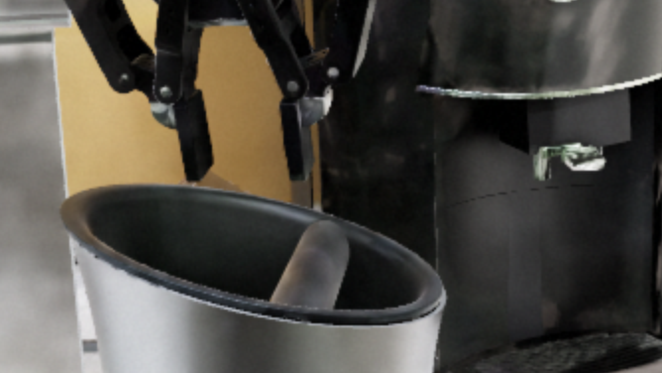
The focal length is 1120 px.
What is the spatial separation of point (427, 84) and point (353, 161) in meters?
0.059

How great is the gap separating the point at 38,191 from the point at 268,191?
153mm

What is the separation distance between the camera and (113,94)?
1.034 m

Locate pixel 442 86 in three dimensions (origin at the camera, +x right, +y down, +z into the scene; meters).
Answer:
(0.062, -0.055, 0.623)

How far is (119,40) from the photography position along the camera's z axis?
48.8 cm

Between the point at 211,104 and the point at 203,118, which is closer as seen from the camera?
the point at 203,118

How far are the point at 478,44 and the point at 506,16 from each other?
2.1 centimetres

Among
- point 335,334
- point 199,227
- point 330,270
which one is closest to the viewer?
point 335,334

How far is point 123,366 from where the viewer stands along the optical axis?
467 mm

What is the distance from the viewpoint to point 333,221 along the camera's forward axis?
0.584m

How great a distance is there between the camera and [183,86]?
1.570 feet

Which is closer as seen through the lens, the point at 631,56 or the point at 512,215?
the point at 631,56

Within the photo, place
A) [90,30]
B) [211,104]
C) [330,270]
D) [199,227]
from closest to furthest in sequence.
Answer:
[90,30], [330,270], [199,227], [211,104]

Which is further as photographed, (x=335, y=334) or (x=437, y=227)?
(x=437, y=227)

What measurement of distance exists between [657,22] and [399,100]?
0.539 feet

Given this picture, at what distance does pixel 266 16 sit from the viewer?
0.445 m

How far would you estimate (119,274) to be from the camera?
0.445 metres

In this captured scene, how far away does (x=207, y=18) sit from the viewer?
458 millimetres

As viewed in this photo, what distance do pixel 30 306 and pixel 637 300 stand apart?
0.378 m

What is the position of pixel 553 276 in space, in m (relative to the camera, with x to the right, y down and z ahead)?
(0.142, 0.057, 0.720)

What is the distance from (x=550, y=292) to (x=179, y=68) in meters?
0.346

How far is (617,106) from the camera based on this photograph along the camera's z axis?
65.4 centimetres

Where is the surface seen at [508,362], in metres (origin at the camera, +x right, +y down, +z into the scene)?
(0.107, 0.106, 0.679)
